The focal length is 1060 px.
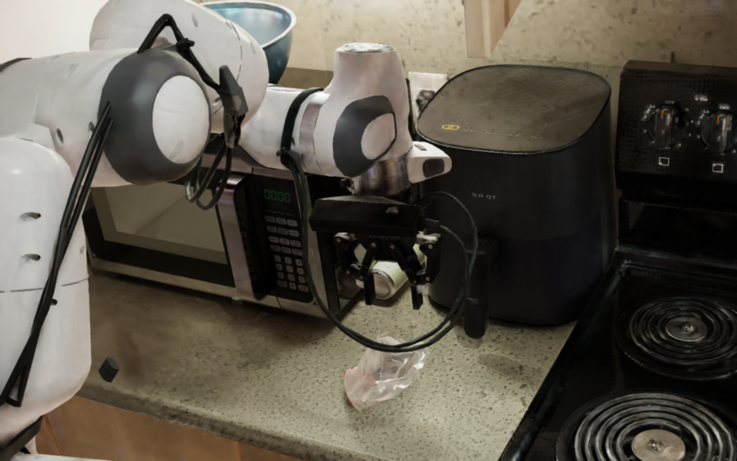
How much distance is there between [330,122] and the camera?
45.46 inches

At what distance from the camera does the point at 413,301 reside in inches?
53.88

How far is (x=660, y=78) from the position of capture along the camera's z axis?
4.689 ft

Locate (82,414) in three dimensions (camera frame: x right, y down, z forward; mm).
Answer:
(-451, 289, 1663)

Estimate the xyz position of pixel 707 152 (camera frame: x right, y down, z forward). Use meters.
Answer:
(0.458, -0.105, 1.427)

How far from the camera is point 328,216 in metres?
1.251

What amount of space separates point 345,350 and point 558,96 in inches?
18.84

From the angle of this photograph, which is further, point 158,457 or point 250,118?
point 158,457

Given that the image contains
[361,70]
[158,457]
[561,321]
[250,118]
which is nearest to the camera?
[250,118]

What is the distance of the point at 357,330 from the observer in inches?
62.41

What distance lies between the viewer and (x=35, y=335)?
742mm

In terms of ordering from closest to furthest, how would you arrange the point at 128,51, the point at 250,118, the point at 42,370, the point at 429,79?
1. the point at 42,370
2. the point at 128,51
3. the point at 250,118
4. the point at 429,79

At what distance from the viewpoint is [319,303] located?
47.32 inches

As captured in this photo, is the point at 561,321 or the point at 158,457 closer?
the point at 561,321

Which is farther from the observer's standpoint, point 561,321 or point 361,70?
point 561,321

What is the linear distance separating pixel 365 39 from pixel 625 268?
0.577 m

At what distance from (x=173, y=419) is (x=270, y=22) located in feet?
2.128

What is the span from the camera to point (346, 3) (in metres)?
1.740

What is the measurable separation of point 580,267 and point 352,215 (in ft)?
1.323

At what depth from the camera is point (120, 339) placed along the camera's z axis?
1.642 m

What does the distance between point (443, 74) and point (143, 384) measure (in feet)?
2.234

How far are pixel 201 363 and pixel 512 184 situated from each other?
1.741 feet

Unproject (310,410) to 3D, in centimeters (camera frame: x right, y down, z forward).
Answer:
(-8.0, 24.4, 143.8)
